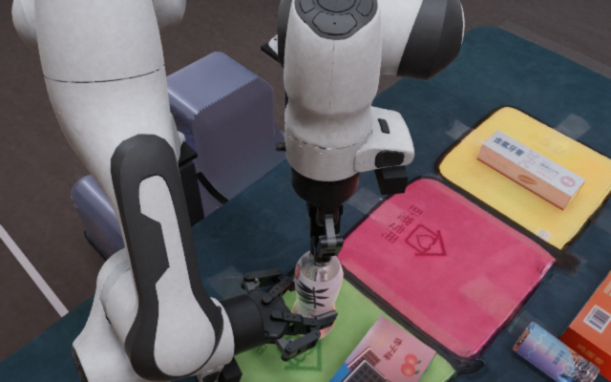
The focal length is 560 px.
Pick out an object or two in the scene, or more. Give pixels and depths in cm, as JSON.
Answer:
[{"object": "pink cloth", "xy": [493, 276], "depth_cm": 94.5}, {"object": "toothpaste box", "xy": [502, 159], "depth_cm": 107.9}]

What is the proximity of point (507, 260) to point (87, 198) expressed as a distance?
1.08 metres

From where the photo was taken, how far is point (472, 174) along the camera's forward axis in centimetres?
110.2

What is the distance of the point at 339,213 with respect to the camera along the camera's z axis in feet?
2.09

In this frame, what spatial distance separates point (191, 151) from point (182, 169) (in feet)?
0.14

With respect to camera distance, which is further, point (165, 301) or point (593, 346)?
point (593, 346)

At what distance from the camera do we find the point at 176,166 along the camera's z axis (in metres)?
0.52

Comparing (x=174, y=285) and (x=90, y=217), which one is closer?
(x=174, y=285)

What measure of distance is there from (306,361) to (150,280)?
0.40m

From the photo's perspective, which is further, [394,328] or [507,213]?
[507,213]

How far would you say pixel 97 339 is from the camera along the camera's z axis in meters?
0.62

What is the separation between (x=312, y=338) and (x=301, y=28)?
1.461ft

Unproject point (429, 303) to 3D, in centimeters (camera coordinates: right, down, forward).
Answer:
(20.2, 18.3, 90.9)

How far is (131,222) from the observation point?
50.0cm

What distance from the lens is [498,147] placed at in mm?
1090

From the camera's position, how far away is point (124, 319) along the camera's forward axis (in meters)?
0.56

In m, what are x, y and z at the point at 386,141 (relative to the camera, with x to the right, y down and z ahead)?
(0.081, -0.049, 0.555)

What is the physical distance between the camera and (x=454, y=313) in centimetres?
89.7
